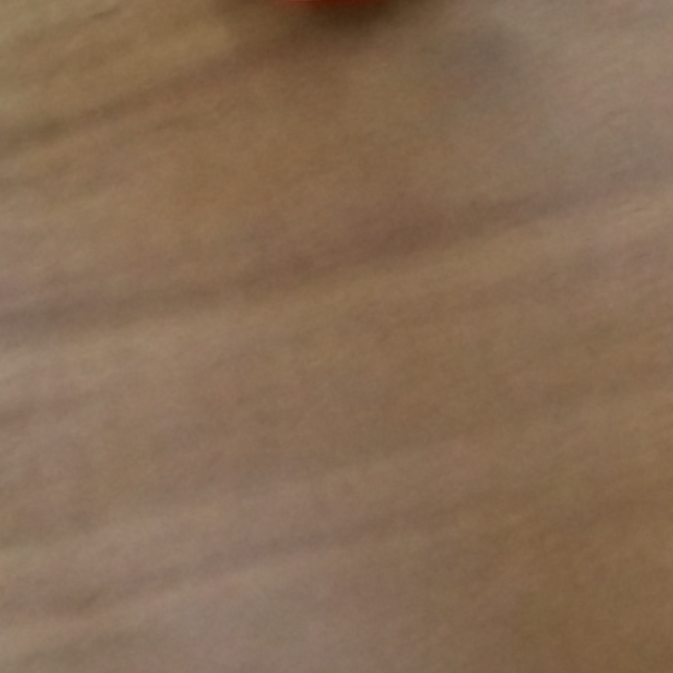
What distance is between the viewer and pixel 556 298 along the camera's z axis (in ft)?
0.386

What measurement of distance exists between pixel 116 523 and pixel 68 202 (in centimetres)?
4.9

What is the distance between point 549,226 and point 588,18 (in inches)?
1.23

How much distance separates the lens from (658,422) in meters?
0.117

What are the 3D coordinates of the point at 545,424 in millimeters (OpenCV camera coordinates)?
(32, 13, 118)

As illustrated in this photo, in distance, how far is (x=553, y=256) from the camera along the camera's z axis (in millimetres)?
117

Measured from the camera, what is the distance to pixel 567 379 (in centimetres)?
11.8

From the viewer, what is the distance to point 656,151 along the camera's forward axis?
0.116m

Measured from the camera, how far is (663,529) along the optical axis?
11.8 centimetres

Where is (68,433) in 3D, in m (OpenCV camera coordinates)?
(-0.040, 0.015, 0.121)

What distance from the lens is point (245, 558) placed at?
0.395 feet

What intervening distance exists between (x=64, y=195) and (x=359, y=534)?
68 mm

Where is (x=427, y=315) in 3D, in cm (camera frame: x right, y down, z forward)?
(1.4, -0.3, 11.8)

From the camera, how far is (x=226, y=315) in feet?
0.393

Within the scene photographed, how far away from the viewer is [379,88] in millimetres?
118
